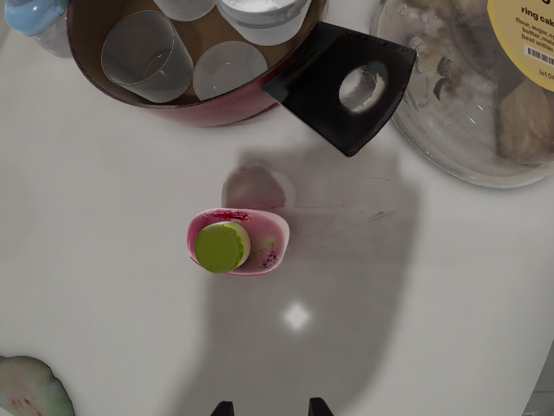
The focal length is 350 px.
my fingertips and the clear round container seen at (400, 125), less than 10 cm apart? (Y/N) N.
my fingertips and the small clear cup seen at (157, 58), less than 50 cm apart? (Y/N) Y.
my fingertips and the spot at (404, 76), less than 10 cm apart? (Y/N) N.
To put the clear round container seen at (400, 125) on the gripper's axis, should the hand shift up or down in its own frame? Up.
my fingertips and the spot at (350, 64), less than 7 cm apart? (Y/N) N.
